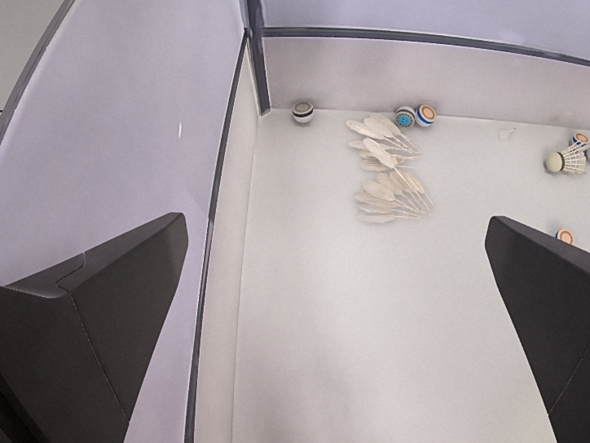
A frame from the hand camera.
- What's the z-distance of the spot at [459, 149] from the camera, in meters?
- That's 0.478 meters.
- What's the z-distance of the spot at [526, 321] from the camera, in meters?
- That's 0.084 meters.
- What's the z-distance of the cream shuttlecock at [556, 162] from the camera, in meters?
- That's 0.439 meters.
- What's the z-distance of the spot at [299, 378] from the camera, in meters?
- That's 0.386 meters.
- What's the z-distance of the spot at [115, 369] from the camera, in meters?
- That's 0.072 meters.
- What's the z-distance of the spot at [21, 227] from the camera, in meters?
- That's 0.103 meters.
